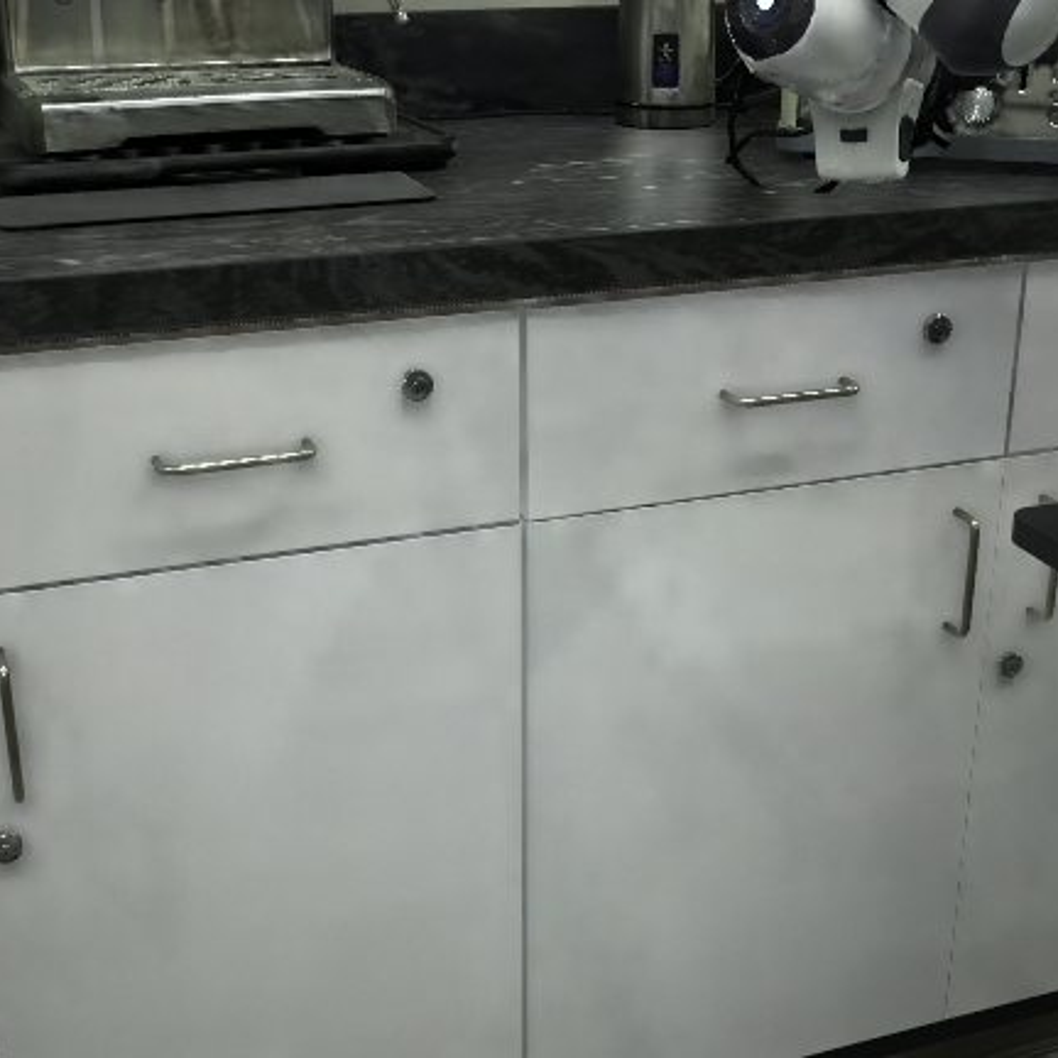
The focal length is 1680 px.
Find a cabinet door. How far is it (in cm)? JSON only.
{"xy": [780, 789], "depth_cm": 139.2}
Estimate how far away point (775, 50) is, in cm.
107.5
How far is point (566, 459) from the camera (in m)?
1.214
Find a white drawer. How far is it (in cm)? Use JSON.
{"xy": [860, 385], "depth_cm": 128.2}
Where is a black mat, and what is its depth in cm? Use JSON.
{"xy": [248, 202], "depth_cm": 124.5}
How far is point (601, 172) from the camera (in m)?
1.392
